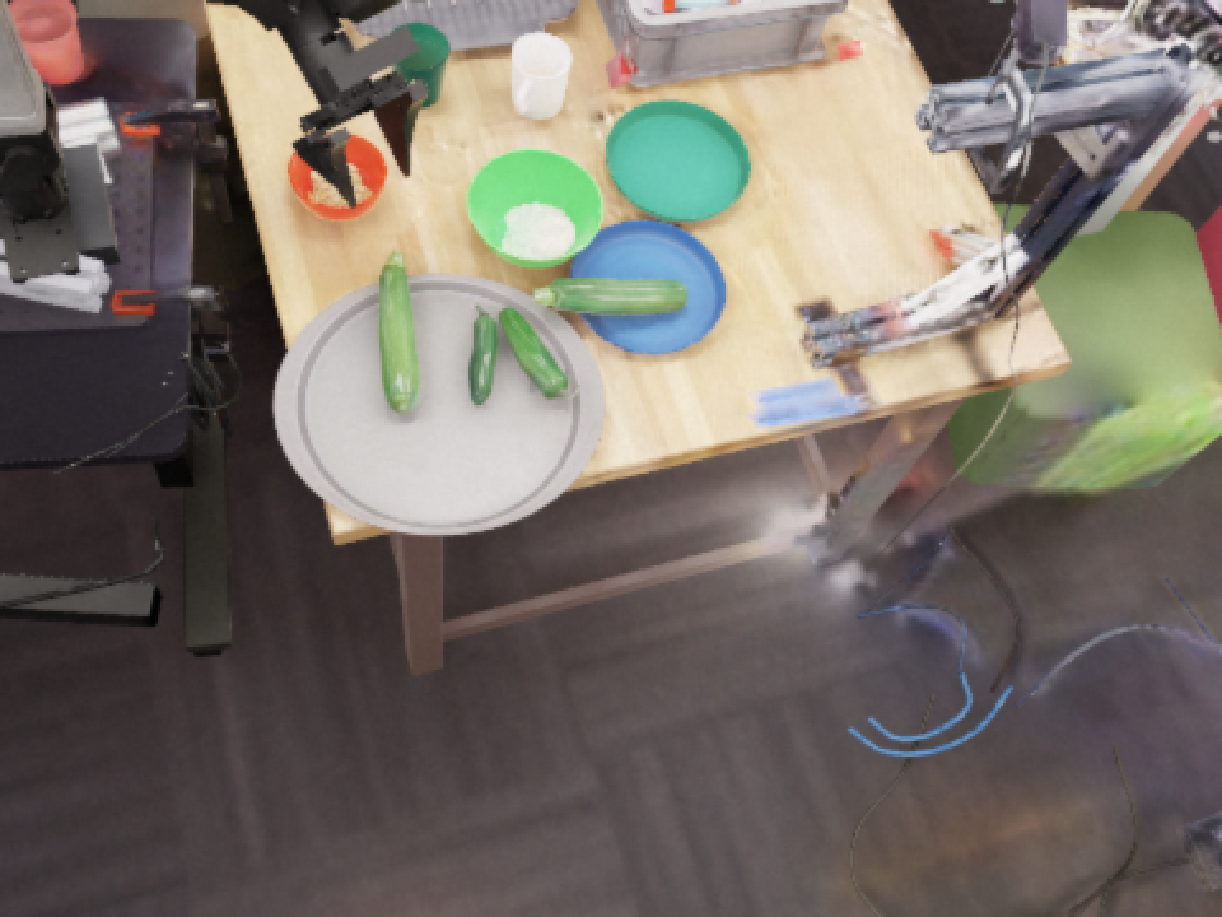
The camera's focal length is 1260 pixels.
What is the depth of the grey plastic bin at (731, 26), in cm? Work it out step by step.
True size ≈ 28.3 cm
Edge pixels: (611, 43), (822, 43)
Apparent size = 822 − 611 = 211 px
Distance = focal length × true size ÷ apparent size = 1260 × 28.3 ÷ 211 = 169.0 cm
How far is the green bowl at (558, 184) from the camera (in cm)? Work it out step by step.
True size ≈ 14.8 cm
Edge pixels: (490, 160), (580, 250)
Apparent size = √((580 − 490)² + (250 − 160)²) = 127 px
Distance = focal length × true size ÷ apparent size = 1260 × 14.8 ÷ 127 = 146.8 cm
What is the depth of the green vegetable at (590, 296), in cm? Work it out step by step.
True size ≈ 17.9 cm
Edge pixels: (534, 296), (686, 296)
Apparent size = 686 − 534 = 152 px
Distance = focal length × true size ÷ apparent size = 1260 × 17.9 ÷ 152 = 148.4 cm
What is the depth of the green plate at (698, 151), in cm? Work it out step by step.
True size ≈ 18.4 cm
Edge pixels: (605, 161), (751, 161)
Apparent size = 751 − 605 = 146 px
Distance = focal length × true size ÷ apparent size = 1260 × 18.4 ÷ 146 = 158.8 cm
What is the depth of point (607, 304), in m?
1.432
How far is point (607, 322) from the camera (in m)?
1.475
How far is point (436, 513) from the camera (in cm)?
134.0
